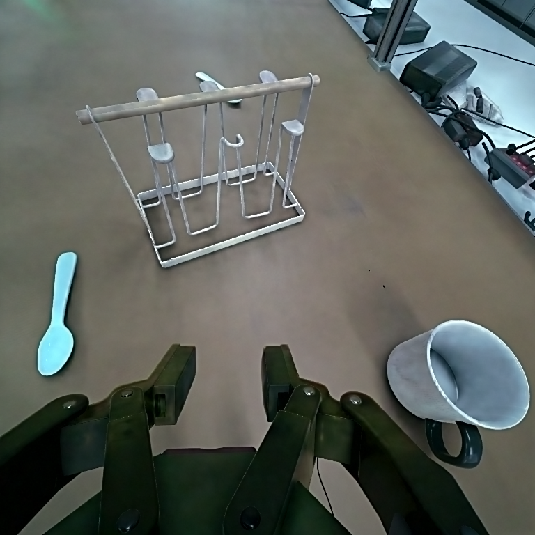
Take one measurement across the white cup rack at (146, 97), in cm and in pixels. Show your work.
Actual span ≈ 18.3 cm
Edge pixels: (196, 92), (245, 240)
Span in the image = sqrt((245 - 196)^2 + (240 - 92)^2) = 156 px
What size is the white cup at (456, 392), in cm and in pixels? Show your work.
Actual span ≈ 10.9 cm
Edge pixels: (419, 417), (514, 355)
Span in the image = sqrt((514 - 419)^2 + (417 - 355)^2) = 113 px
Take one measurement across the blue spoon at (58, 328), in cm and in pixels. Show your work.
Actual span ≈ 15.3 cm
Edge pixels: (49, 375), (75, 253)
Span in the image = sqrt((75 - 49)^2 + (375 - 253)^2) = 125 px
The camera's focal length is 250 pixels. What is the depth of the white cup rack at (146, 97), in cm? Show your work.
Depth = focal length * actual span / span in the image = 250 * 18.3 / 156 = 29.3 cm
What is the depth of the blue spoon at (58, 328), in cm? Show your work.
Depth = focal length * actual span / span in the image = 250 * 15.3 / 125 = 30.6 cm
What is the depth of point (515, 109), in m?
0.705
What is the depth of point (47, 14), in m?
0.667
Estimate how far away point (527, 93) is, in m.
0.761
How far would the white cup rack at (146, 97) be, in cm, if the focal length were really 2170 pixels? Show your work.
Depth = focal length * actual span / span in the image = 2170 * 18.3 / 156 = 254.6 cm
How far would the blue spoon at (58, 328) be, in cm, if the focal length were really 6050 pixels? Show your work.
Depth = focal length * actual span / span in the image = 6050 * 15.3 / 125 = 740.5 cm
